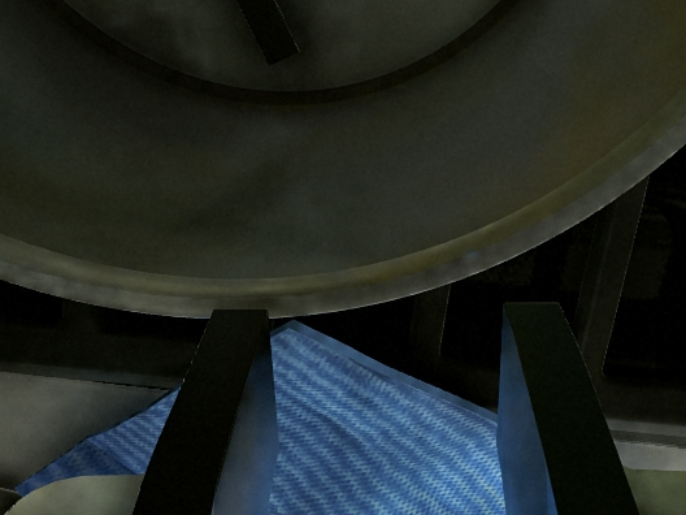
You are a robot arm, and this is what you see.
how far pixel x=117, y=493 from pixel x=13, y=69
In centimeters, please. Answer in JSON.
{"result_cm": 12.6}

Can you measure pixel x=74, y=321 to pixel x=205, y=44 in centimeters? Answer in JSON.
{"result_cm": 9.0}

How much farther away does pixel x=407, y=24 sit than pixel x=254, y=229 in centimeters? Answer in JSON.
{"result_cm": 5.3}

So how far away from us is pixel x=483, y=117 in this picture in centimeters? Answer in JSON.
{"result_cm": 16.5}

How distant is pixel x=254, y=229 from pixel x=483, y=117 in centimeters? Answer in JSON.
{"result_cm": 5.3}

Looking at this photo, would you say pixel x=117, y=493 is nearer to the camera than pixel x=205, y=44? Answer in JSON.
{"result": true}

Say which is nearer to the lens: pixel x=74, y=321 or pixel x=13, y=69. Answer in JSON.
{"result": "pixel x=13, y=69"}

